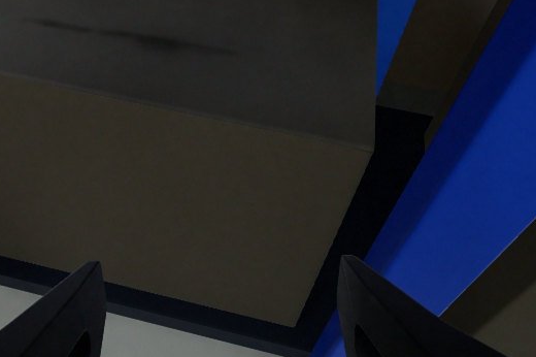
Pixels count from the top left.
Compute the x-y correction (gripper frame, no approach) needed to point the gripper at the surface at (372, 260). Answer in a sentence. The gripper should go 121 millimetres to the right and 182 millimetres down.
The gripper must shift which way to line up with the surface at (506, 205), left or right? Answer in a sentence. To reach the surface at (506, 205), the hand has to go right.
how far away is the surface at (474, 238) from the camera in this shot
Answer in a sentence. The estimated depth of the surface at (474, 238) from the camera is 301 millimetres.
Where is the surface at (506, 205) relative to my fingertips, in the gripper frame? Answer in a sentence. The gripper should go 158 millimetres to the right, 76 millimetres down and 138 millimetres forward.
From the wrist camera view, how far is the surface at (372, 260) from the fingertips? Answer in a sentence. The surface at (372, 260) is located 311 millimetres from the end effector's fingertips.
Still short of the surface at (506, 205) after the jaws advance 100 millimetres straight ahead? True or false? True
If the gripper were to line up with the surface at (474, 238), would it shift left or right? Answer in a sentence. For alignment with the surface at (474, 238), the direction of travel is right.
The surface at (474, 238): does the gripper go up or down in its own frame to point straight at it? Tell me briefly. Shift down.
